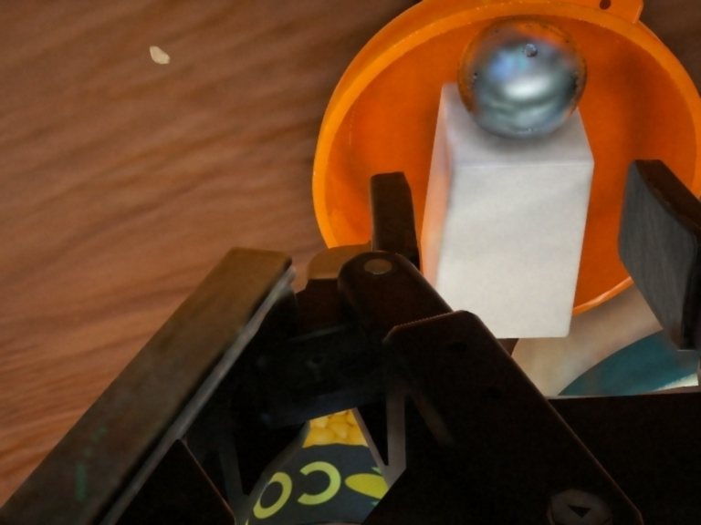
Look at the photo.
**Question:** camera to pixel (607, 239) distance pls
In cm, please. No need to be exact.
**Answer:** Approximately 22 centimeters.

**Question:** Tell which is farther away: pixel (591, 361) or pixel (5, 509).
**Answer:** Pixel (591, 361) is more distant.

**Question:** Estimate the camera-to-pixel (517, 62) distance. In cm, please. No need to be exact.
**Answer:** Estimated at 15 centimeters.

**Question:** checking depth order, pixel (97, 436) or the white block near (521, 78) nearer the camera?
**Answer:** That's pixel (97, 436).

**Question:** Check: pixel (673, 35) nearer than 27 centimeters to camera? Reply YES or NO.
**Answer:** YES.

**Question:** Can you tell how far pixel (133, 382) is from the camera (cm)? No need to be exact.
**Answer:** I'd estimate 10 centimeters.

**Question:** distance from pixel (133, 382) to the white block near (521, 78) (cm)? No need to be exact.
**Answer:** It comes to 10 centimeters.

